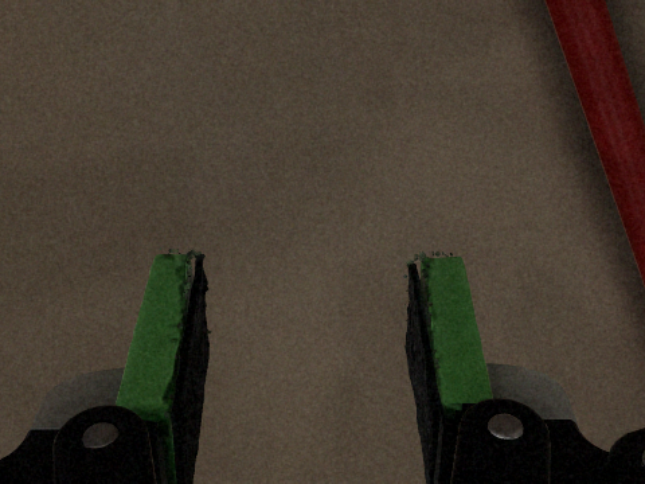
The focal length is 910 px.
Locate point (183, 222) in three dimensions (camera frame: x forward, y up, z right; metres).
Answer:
(0.222, 0.005, -0.034)

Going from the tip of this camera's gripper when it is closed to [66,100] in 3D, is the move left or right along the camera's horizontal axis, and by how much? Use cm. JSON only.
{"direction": "left", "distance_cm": 5.6}

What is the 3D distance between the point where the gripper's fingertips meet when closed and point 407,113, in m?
0.065

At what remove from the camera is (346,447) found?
0.839 ft

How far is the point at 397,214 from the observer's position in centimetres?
22.0

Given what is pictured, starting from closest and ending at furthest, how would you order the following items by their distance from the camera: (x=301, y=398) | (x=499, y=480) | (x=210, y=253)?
(x=499, y=480), (x=210, y=253), (x=301, y=398)

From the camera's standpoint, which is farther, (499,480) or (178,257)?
(178,257)

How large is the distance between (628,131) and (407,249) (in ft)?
0.196

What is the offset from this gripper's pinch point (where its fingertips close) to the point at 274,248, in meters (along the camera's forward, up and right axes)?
(0.063, 0.009, -0.009)

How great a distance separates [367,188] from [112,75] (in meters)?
0.064

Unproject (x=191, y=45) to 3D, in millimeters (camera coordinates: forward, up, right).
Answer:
(201, 43, -29)

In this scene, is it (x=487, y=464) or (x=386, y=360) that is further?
(x=386, y=360)

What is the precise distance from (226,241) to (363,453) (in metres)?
0.077

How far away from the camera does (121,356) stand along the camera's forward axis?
0.795 ft

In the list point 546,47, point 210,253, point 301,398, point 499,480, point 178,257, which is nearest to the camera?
point 499,480

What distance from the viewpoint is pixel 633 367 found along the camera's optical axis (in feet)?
0.790

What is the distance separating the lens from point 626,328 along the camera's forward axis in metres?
0.235

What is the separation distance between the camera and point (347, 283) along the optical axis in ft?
0.754

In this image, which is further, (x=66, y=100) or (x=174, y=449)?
(x=66, y=100)

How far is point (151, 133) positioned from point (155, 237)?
0.027 m

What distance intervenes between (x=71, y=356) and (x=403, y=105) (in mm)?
111

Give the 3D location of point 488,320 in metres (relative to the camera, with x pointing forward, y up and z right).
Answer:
(0.234, -0.020, 0.043)

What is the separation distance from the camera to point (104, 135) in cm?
21.2

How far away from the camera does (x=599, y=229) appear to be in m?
0.221

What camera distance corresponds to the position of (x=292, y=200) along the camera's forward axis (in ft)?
0.719

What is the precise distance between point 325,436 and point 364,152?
86 millimetres

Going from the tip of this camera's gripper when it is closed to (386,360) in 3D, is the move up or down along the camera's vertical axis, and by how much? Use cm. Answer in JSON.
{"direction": "down", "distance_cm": 2.1}
